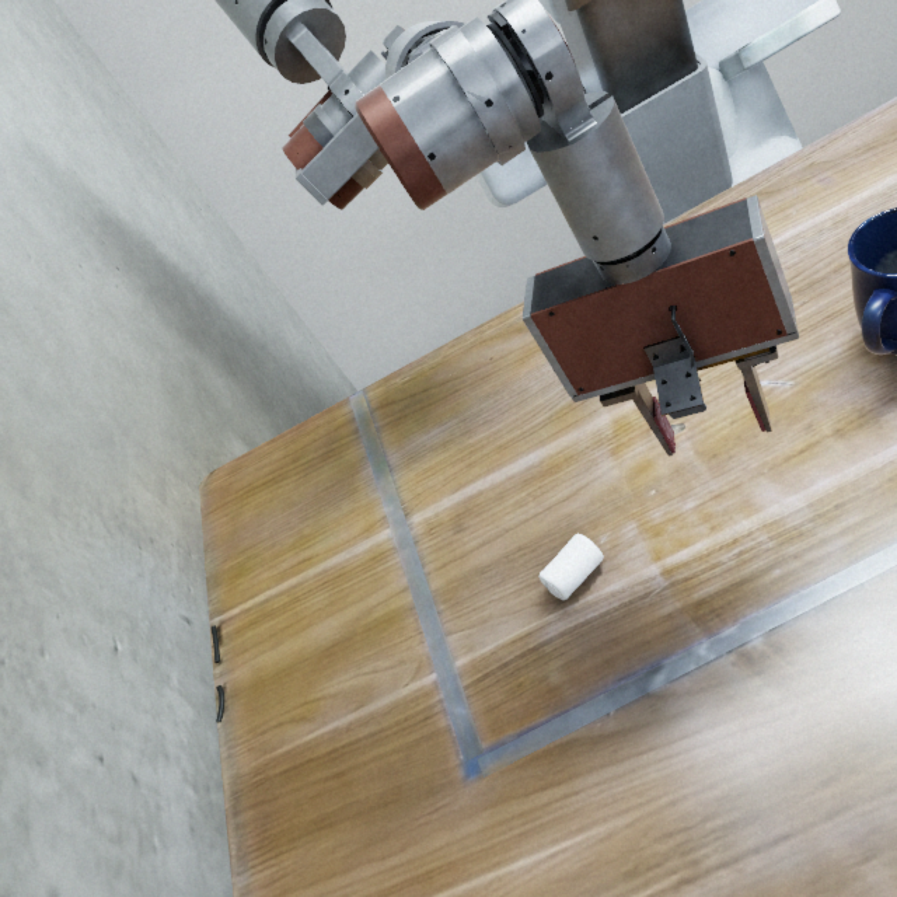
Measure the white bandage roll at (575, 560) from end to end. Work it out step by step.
Real size ≈ 5.6 cm
Edge pixels: (549, 591), (592, 542)
Size in the image = √((592 - 549)² + (591 - 542)²) = 65 px
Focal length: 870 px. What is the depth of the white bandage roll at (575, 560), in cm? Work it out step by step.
Depth = focal length · real size / size in the image = 870 · 5.6 / 65 = 75.0 cm
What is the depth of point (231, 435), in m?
1.238
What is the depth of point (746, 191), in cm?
95.8
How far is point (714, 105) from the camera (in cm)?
113.9
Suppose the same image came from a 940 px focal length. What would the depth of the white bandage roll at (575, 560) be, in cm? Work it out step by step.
Depth = focal length · real size / size in the image = 940 · 5.6 / 65 = 81.0 cm
